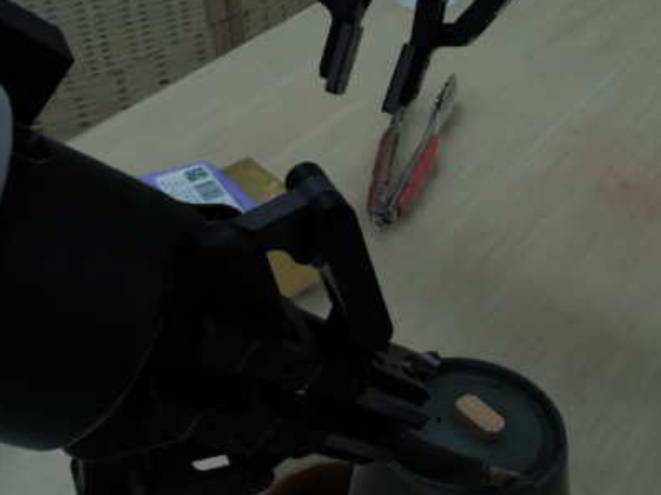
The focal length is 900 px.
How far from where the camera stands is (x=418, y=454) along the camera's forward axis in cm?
29.8

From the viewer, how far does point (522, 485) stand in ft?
1.101

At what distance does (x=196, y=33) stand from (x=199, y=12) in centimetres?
3.4

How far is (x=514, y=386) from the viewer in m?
0.394

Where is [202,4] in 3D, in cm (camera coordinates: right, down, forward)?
(-19.2, -36.8, 136.3)

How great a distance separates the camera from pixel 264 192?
656 millimetres

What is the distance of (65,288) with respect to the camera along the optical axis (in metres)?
0.201

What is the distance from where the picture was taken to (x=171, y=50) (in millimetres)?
1379

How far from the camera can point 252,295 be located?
25.0cm

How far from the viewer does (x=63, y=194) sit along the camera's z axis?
0.206m

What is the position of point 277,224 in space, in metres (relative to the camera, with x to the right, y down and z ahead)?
(-0.014, -0.006, 0.248)

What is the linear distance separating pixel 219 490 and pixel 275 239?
0.292 feet

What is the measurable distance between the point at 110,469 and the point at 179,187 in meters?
0.361

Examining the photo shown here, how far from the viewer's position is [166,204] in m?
0.234

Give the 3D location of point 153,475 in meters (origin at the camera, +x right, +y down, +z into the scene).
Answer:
(-0.054, 0.070, 0.282)
